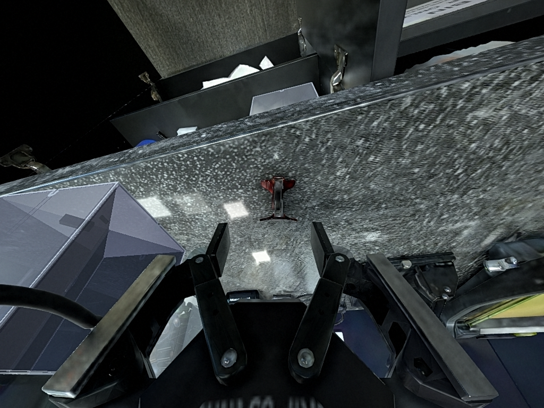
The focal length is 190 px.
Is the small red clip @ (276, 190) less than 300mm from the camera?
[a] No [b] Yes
b

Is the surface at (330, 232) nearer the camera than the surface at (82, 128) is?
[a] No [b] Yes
b

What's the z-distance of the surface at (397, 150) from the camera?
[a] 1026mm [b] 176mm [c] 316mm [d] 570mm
b

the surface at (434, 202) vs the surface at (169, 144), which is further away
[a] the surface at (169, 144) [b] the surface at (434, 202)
b

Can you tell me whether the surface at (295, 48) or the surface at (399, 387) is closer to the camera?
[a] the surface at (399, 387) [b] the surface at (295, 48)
a

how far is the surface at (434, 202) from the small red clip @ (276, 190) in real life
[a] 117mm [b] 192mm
b

